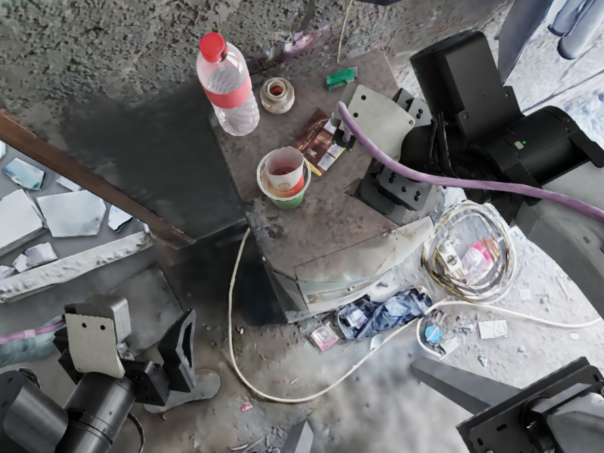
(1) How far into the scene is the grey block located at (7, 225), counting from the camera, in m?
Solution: 1.98
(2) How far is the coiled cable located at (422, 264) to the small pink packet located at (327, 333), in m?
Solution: 0.41
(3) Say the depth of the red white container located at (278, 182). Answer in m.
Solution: 0.71
